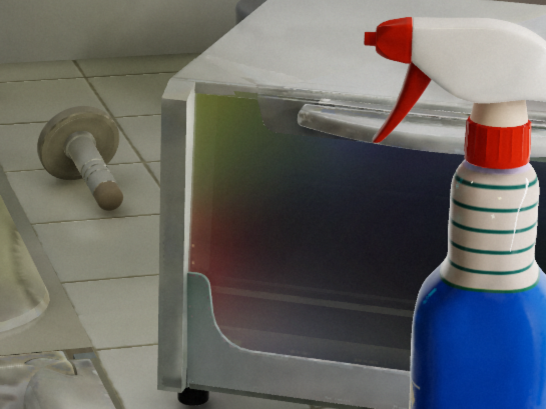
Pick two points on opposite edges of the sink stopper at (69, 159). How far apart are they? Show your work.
Actual size ≈ 5.4 cm
Endpoints: (40, 161), (113, 157)
Apparent size = √((113 - 40)² + (161 - 157)²) = 73 px
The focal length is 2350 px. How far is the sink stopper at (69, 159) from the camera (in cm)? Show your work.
Distance from the camera = focal length × actual size / apparent size = 2350 × 5.4 / 73 = 173.8 cm
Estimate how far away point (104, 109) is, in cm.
183.9
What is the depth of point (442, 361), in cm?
110.4
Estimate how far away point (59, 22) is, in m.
1.953
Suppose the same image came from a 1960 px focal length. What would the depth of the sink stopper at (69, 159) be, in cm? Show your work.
Distance from the camera = focal length × actual size / apparent size = 1960 × 5.4 / 73 = 145.0 cm
